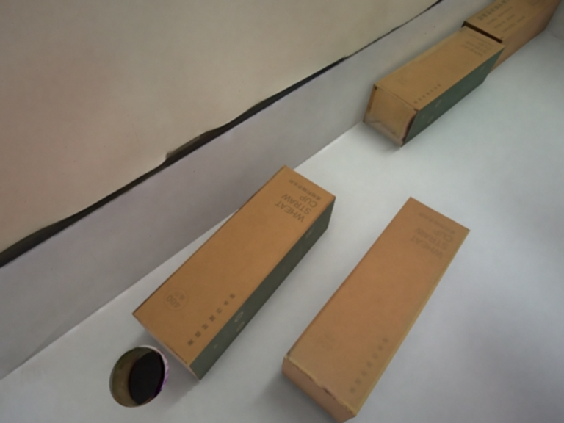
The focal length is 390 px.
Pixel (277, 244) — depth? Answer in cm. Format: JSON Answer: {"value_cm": 35.8}
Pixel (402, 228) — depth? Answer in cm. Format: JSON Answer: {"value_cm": 37.4}
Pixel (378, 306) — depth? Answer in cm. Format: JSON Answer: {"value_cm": 32.9}
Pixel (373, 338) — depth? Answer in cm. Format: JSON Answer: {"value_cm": 31.4}
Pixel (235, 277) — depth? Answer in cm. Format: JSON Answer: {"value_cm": 33.8}
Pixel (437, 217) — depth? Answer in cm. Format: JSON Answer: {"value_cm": 38.2}
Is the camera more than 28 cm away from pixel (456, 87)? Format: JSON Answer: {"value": true}
